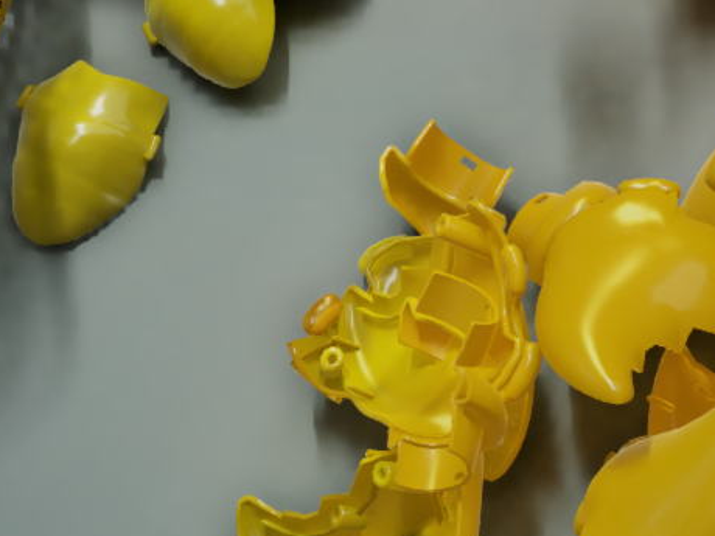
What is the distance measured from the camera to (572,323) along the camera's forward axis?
822 mm

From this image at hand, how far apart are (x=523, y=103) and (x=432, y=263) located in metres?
0.06

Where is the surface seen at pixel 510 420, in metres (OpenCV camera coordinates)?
(0.035, 0.035, 0.869)

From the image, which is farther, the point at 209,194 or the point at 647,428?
the point at 209,194

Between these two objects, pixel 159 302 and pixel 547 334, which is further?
pixel 159 302

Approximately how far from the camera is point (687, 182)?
87.8 cm

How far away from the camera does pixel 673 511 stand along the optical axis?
0.80 meters

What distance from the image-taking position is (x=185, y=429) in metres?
0.90

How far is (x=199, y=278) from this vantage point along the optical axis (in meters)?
0.91

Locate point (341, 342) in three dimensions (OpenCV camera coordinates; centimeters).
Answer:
(-0.4, 1.7, 87.4)

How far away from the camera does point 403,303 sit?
0.87 m

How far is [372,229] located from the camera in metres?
0.90

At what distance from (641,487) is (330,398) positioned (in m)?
0.09

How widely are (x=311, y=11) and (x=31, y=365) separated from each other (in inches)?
4.32

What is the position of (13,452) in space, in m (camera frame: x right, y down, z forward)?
(-0.082, 0.044, 0.910)

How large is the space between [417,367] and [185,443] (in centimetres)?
6.6

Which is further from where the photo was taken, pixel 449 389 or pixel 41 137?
pixel 41 137

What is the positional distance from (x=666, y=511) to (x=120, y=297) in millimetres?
171

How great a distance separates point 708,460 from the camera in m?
0.81

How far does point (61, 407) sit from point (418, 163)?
10.6 cm

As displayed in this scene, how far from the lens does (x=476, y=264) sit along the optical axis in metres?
0.86
